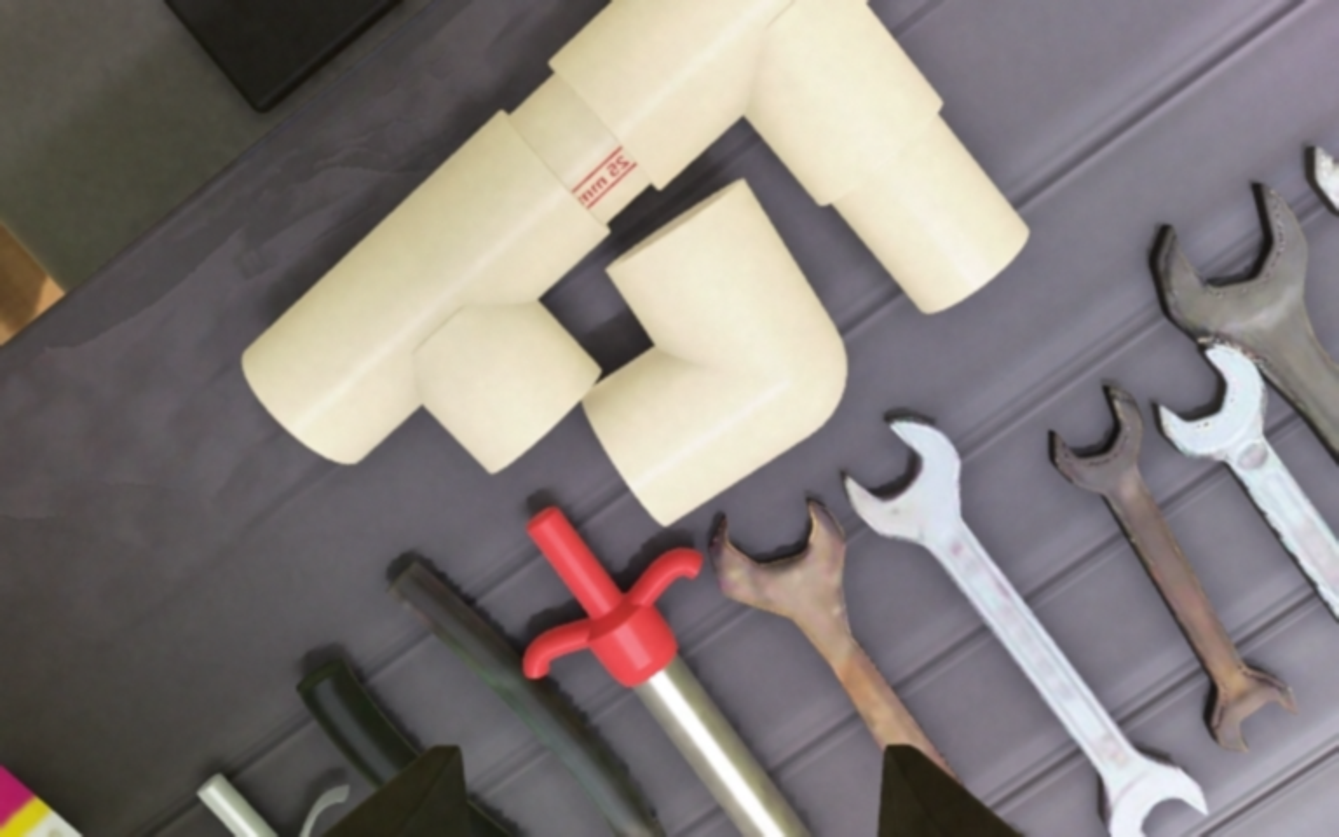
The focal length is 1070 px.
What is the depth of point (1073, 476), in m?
0.283
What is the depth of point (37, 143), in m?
0.479
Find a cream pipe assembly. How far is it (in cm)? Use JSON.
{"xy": [813, 72], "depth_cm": 22.8}
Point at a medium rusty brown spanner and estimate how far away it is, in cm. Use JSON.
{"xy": [768, 586], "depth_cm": 28.5}
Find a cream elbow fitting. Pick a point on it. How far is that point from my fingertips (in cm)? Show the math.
Where the fingertips would meet: pixel (673, 792), depth ≈ 11.2 cm
Cream elbow fitting: pixel (787, 363), depth ≈ 24.0 cm
Ahead = object depth - fingertip depth = 24.0 - 11.2 = 12.8 cm
Right of the fingertips ≈ 2.6 cm
Down from the fingertips ≈ -5.2 cm
Straight-line distance = √(ahead² + right² + down²) = √(12.8² + 2.6² + (-5.2)²) = 14.1 cm
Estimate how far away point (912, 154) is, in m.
0.235
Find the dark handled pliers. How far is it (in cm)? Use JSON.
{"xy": [462, 640], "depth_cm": 28.0}
